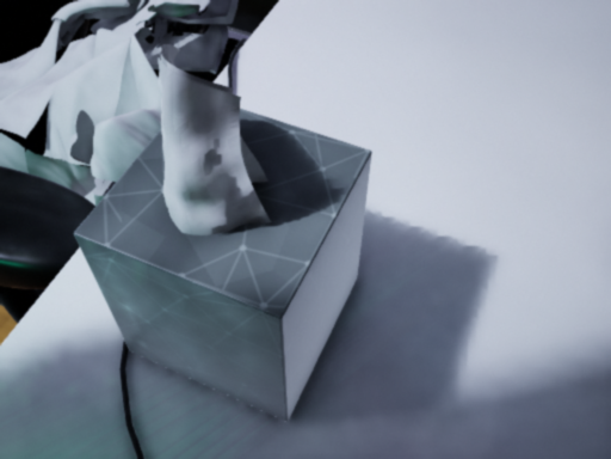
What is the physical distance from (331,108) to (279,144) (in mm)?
208

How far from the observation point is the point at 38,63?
2.454 feet

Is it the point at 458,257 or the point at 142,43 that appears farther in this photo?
the point at 142,43

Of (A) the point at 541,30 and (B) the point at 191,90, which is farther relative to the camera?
(A) the point at 541,30

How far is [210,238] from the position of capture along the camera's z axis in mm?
303

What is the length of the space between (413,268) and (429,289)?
0.063 ft

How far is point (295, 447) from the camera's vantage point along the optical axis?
368mm

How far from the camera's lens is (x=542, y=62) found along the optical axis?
0.57 meters

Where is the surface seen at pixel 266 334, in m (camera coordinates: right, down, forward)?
(-0.018, 0.048, 0.296)

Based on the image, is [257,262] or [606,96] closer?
[257,262]

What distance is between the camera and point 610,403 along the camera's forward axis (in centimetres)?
38.4

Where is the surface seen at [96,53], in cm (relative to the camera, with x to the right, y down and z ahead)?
(-23.4, -19.7, 72.0)

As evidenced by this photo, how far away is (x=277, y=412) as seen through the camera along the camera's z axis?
0.37m

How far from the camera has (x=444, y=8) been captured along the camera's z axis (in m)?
0.62

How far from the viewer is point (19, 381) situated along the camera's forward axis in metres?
0.39

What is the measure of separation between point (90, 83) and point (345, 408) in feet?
1.46

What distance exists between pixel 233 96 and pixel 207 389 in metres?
0.20
